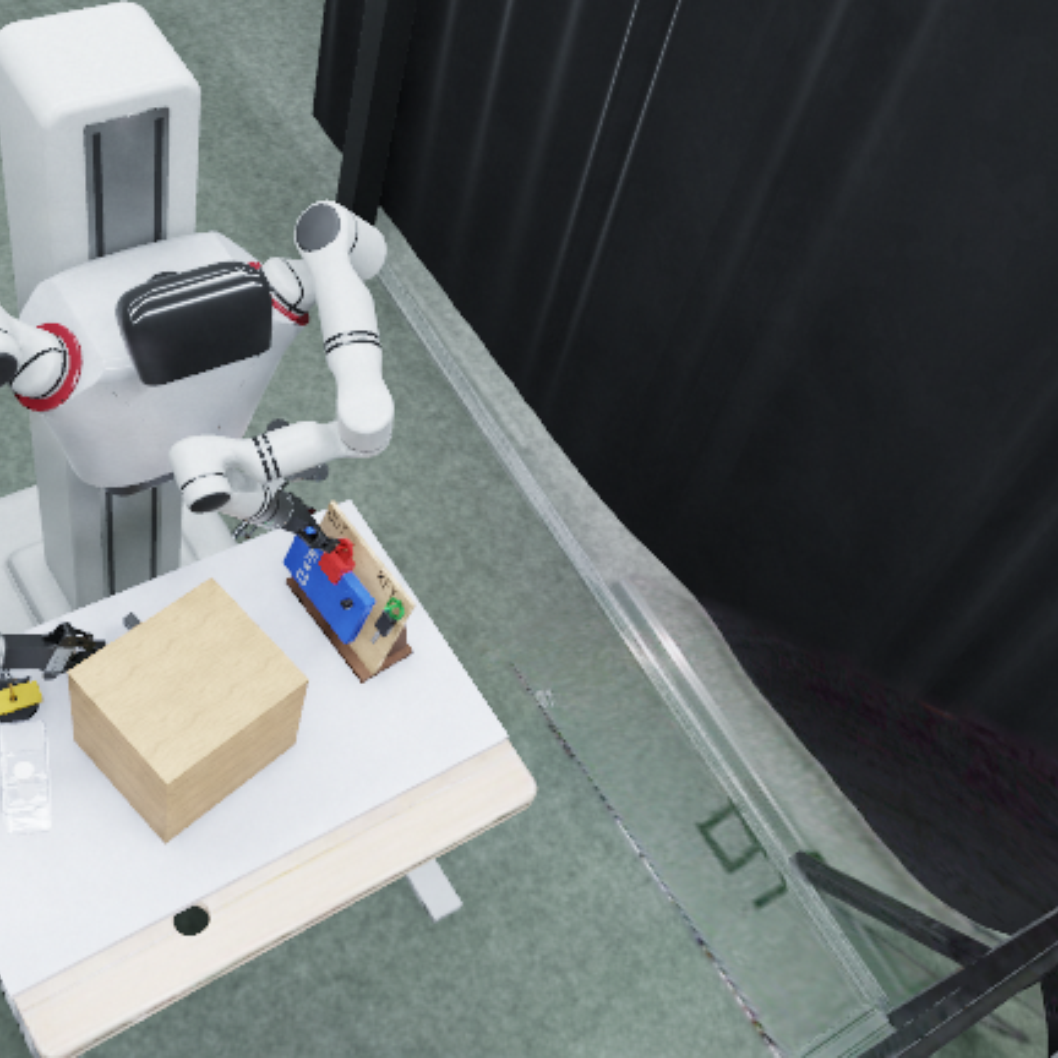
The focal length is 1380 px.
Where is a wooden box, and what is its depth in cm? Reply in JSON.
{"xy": [135, 706], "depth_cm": 183.5}
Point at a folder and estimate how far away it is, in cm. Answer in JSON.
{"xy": [348, 598], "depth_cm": 211.1}
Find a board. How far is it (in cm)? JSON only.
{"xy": [383, 657], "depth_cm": 214.4}
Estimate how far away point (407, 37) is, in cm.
310.9
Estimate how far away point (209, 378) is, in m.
1.735
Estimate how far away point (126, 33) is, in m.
1.602
